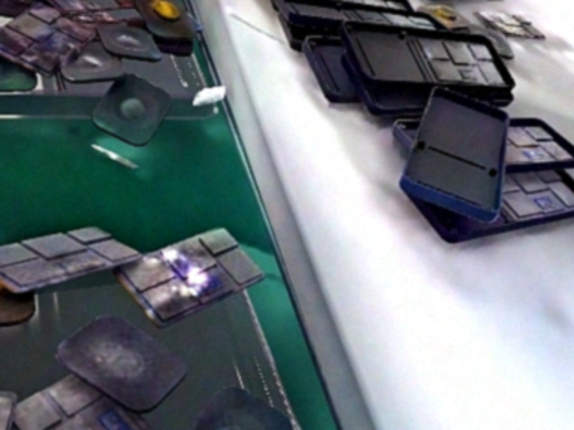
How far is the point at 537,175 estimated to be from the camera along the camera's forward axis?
377mm

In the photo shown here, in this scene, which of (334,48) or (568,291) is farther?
(334,48)

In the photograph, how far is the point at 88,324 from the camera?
28.0cm

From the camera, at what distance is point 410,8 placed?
517mm

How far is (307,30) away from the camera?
0.449 metres

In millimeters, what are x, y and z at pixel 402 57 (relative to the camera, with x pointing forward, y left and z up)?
(406, -77, 104)

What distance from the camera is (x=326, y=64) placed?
0.400 metres

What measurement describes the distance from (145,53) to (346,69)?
0.141m

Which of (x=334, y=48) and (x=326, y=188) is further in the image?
(x=334, y=48)

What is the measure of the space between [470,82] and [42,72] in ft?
0.892

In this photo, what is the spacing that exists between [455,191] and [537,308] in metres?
0.072

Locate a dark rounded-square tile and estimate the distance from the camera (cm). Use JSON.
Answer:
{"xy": [117, 344], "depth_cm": 27.8}

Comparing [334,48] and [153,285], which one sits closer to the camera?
[153,285]

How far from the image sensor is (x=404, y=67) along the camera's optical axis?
0.400 meters

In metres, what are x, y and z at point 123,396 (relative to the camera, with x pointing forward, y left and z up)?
(0.255, 0.066, -0.074)

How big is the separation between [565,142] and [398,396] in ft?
0.803

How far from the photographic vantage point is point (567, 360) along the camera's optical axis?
272mm

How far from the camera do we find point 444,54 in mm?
420

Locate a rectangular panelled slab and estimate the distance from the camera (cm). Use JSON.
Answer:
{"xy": [210, 268], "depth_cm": 32.0}
